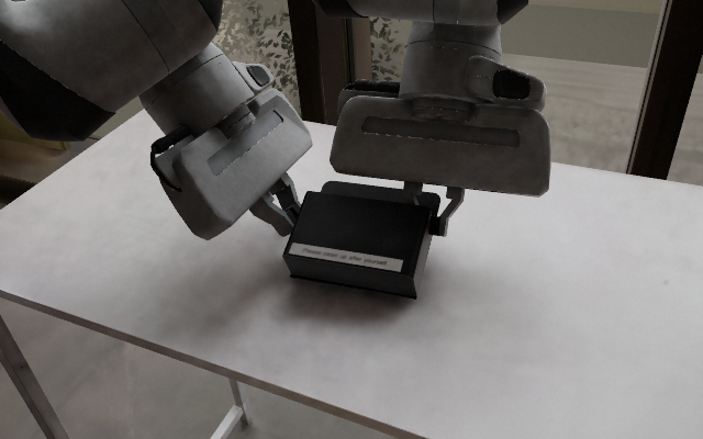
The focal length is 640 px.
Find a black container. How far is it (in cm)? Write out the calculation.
Location: (354, 229)
Edges: (294, 223), (429, 246)
Span in the image = √((429 − 294)² + (246 − 223)²) = 137 px
Actual span ≈ 12.5 cm
Depth = focal length × actual span ÷ span in the image = 640 × 12.5 ÷ 137 = 58.4 cm
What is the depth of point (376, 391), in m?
0.50
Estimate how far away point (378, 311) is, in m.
0.57
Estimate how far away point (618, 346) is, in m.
0.52
